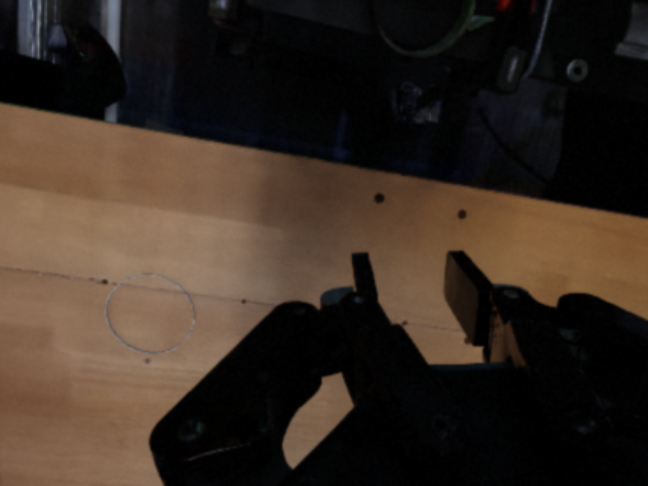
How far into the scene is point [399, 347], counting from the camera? approx. 10 centimetres
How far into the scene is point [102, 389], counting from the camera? approx. 41 centimetres
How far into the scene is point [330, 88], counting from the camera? approx. 116 centimetres
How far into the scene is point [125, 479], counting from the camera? approx. 44 centimetres
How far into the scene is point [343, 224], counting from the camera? approx. 38 centimetres
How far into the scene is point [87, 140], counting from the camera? approx. 36 centimetres
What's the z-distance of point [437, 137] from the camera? approx. 120 centimetres
